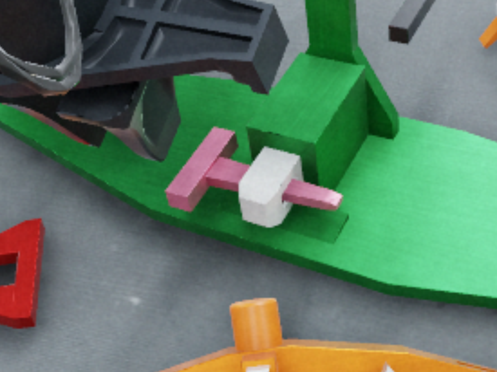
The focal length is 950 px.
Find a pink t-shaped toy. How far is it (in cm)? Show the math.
Location: (188, 188)
Endpoints: (189, 159), (229, 189)
Size in the image = sqrt((229 - 189)**2 + (189 - 159)**2) = 50 px
True size ~ 2.4 cm
Distance = focal length * true size / size in the image = 950 * 2.4 / 50 = 45.6 cm
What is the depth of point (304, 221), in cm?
43.0
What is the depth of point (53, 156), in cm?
50.0
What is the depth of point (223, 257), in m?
0.44
